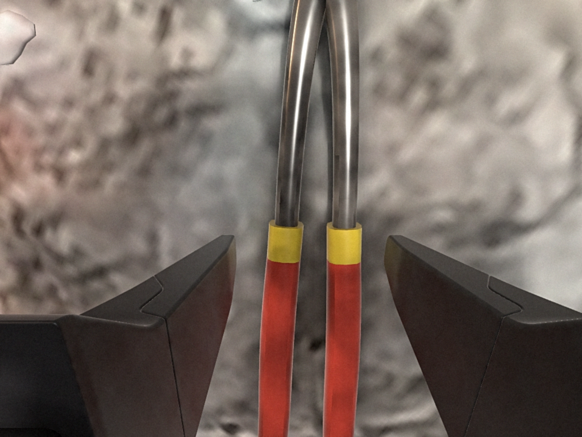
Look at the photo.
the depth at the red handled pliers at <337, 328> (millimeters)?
Roughly 124 millimeters.
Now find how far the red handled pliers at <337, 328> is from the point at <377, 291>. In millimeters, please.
Close to 25 millimeters.
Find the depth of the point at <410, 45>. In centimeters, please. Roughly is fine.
I'd say 11 centimeters.
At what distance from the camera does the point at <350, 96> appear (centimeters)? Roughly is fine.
Roughly 11 centimeters from the viewpoint.
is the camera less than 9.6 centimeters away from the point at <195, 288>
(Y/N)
Y
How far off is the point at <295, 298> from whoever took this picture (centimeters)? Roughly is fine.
Its depth is about 12 centimeters.
